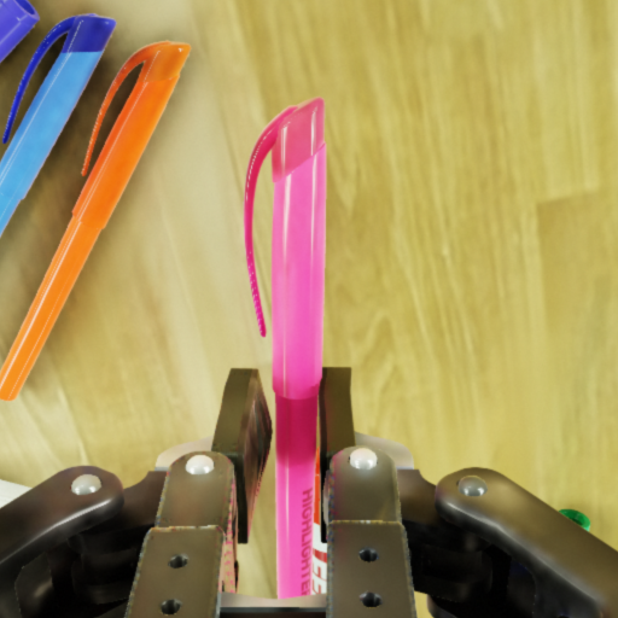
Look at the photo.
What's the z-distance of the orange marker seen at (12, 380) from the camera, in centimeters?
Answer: approximately 27 centimeters
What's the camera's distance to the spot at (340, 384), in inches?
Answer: approximately 7 inches
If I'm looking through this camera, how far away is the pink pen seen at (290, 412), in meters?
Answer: approximately 0.17 meters
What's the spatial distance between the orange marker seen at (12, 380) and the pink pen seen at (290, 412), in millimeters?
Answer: approximately 139 millimeters
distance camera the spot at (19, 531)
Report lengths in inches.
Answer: approximately 5 inches
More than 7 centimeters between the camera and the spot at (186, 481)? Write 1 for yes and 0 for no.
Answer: 1
